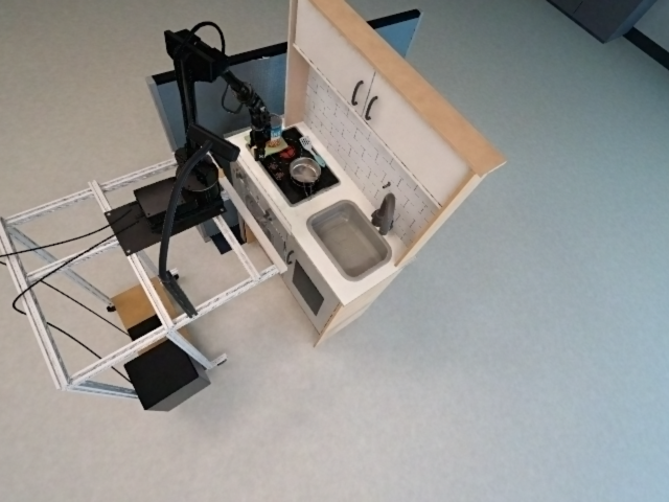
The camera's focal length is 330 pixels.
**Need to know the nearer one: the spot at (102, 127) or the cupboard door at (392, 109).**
the cupboard door at (392, 109)

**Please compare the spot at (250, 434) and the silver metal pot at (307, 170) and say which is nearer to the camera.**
the silver metal pot at (307, 170)

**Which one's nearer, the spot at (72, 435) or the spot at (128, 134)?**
the spot at (72, 435)

